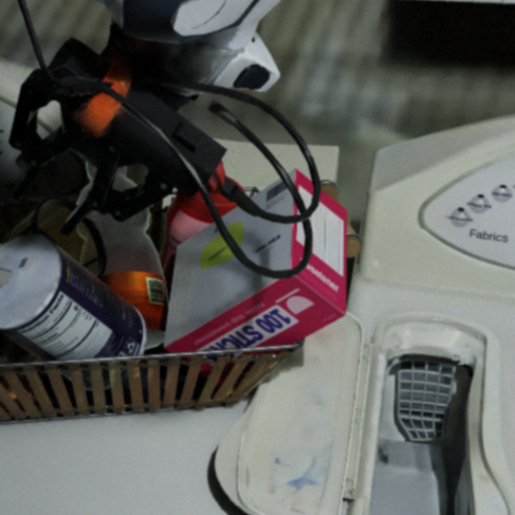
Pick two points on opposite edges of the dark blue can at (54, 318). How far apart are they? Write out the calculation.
Real span ~ 8.3 cm
Edge pixels: (28, 351), (91, 273)
Apparent span = sqrt((91 - 28)**2 + (351 - 273)**2) = 100 px
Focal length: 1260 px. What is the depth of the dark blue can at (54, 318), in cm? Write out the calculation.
Depth = focal length * real span / apparent span = 1260 * 8.3 / 100 = 104.6 cm
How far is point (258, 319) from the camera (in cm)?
103.3
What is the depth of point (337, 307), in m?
1.01
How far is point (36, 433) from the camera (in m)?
1.10
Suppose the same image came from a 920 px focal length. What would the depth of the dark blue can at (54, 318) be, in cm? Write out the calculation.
Depth = focal length * real span / apparent span = 920 * 8.3 / 100 = 76.4 cm
